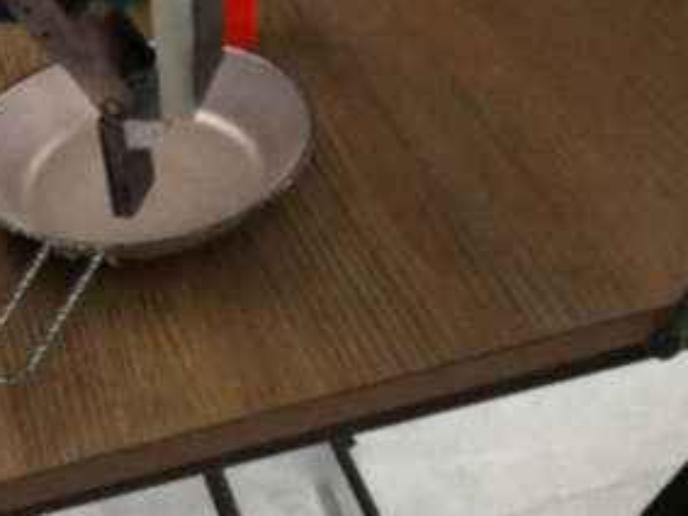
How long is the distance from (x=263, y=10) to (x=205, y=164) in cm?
11.7

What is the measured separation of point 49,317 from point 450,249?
0.477 ft

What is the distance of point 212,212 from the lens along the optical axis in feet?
1.87

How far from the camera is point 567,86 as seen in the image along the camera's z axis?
62.6 centimetres

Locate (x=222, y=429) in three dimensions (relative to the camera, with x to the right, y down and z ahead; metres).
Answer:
(-0.039, 0.056, 0.490)

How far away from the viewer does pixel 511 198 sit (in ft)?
1.88

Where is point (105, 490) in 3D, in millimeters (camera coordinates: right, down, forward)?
(-80, 79, 507)

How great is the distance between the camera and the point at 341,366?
0.51 meters

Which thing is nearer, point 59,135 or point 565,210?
point 565,210

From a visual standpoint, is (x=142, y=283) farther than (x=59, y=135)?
No

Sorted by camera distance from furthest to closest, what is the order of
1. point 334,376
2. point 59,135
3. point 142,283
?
point 59,135
point 142,283
point 334,376

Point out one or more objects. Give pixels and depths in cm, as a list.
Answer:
- silver pan [200, 178]: 58.7 cm

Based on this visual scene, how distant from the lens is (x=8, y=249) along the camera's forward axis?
0.56 m

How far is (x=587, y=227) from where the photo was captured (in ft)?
1.83

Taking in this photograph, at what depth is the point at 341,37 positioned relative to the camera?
0.66 metres

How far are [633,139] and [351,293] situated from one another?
136 millimetres

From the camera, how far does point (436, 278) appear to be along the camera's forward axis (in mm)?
539

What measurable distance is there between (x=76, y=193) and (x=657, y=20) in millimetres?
257
